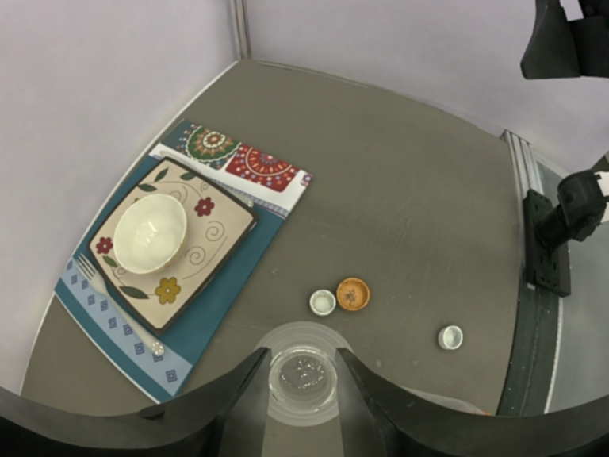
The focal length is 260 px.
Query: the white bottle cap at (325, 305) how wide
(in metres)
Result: About 0.031 m, judging by the image.
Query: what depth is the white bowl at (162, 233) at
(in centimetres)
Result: 33.6 cm from the camera.
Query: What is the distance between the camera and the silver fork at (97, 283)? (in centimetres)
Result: Roughly 30.8 cm from the viewpoint.
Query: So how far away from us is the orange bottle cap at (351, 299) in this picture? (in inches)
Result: I'd say 12.5 in.
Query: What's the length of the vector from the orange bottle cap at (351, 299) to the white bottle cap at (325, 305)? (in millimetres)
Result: Just about 34 mm.
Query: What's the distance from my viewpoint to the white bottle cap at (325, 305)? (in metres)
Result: 0.315 m.
